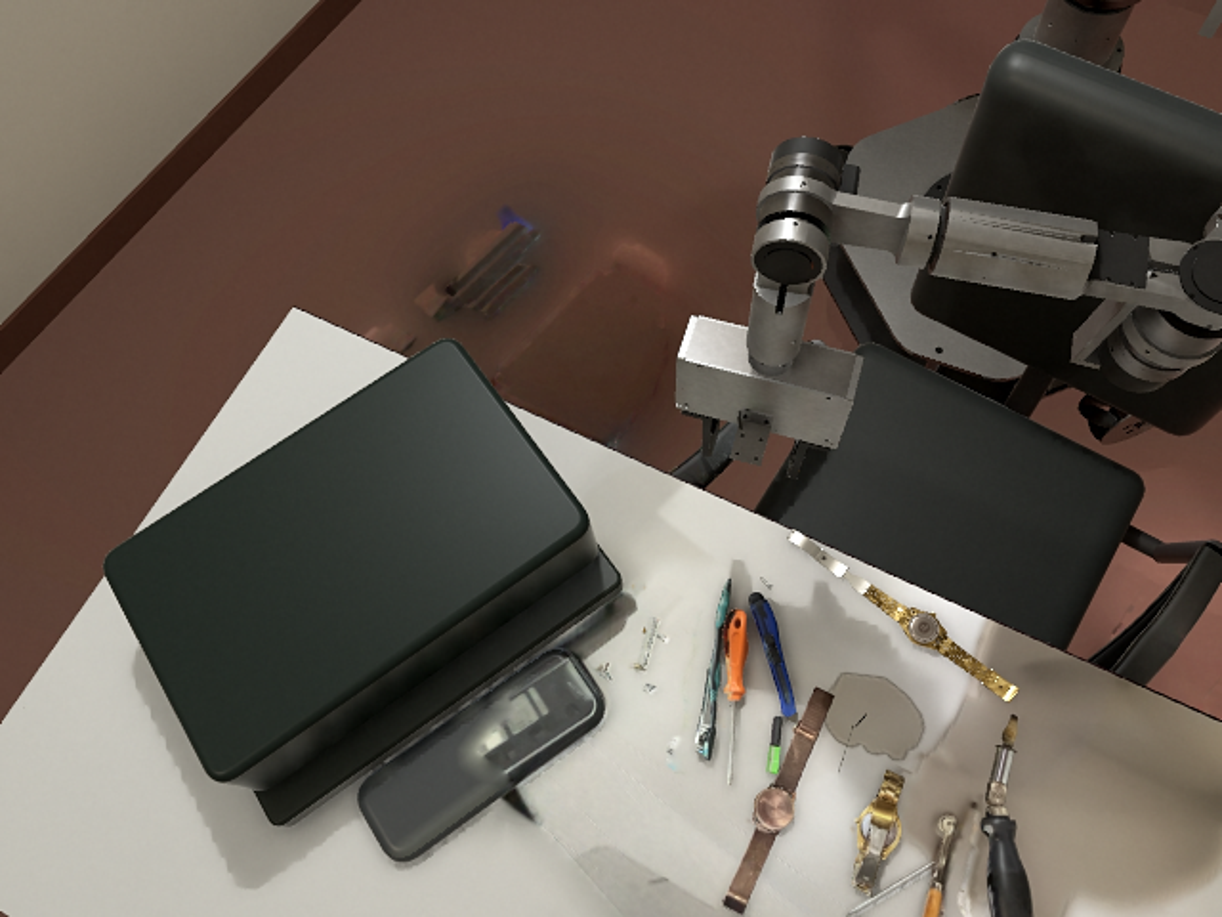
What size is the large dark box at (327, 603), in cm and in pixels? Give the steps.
Actual size ~ 41.5 cm
Edges: (171, 708), (545, 458)
Size in pixels = sqrt((545 - 171)**2 + (708 - 458)**2) = 450 px
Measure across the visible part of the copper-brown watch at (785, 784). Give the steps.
Actual size ~ 22.6 cm
Edges: (724, 907), (831, 693)
Size in pixels = sqrt((831 - 724)**2 + (907 - 693)**2) = 239 px
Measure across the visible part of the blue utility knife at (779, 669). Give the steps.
Actual size ~ 13.6 cm
Edges: (756, 592), (796, 723)
Size in pixels = sqrt((796 - 756)**2 + (723 - 592)**2) = 137 px
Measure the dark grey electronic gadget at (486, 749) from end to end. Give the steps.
Actual size ~ 25.7 cm
Edges: (372, 831), (589, 676)
Size in pixels = sqrt((589 - 372)**2 + (831 - 676)**2) = 267 px
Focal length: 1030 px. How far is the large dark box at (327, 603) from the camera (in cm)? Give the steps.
Distance = focal length * actual size / size in pixels = 1030 * 41.5 / 450 = 95.0 cm
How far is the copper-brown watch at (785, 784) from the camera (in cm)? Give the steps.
Distance = focal length * actual size / size in pixels = 1030 * 22.6 / 239 = 97.4 cm
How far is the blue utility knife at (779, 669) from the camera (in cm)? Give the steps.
Distance = focal length * actual size / size in pixels = 1030 * 13.6 / 137 = 102.2 cm
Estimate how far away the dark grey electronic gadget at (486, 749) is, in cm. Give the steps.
Distance = focal length * actual size / size in pixels = 1030 * 25.7 / 267 = 99.1 cm
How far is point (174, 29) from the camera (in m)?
2.10
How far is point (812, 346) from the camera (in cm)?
82.0
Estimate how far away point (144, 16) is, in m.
2.03
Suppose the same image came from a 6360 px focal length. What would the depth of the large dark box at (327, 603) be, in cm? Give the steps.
Distance = focal length * actual size / size in pixels = 6360 * 41.5 / 450 = 586.5 cm
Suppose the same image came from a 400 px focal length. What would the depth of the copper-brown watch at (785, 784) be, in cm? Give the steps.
Distance = focal length * actual size / size in pixels = 400 * 22.6 / 239 = 37.8 cm
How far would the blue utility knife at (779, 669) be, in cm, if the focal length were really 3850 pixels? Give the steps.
Distance = focal length * actual size / size in pixels = 3850 * 13.6 / 137 = 382.2 cm
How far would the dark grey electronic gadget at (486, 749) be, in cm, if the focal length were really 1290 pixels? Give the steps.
Distance = focal length * actual size / size in pixels = 1290 * 25.7 / 267 = 124.2 cm
